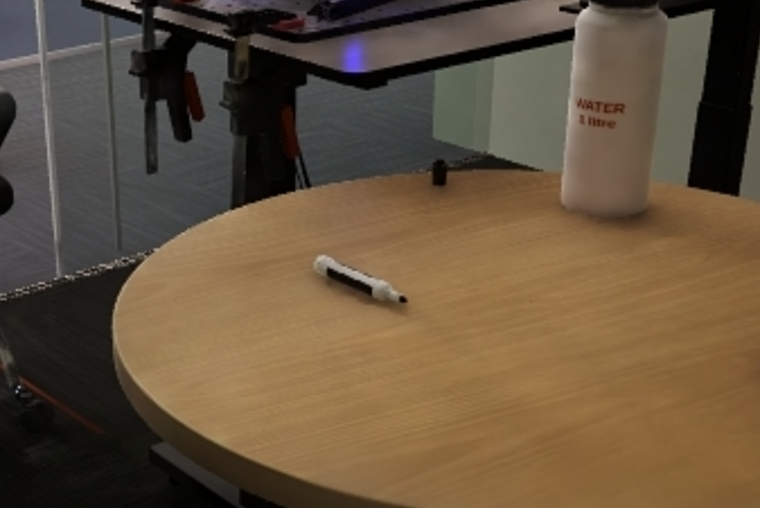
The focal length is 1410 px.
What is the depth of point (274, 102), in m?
1.755
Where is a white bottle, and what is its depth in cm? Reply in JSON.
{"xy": [607, 184], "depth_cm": 146.2}
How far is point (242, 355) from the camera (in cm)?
121.0
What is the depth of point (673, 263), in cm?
136.3
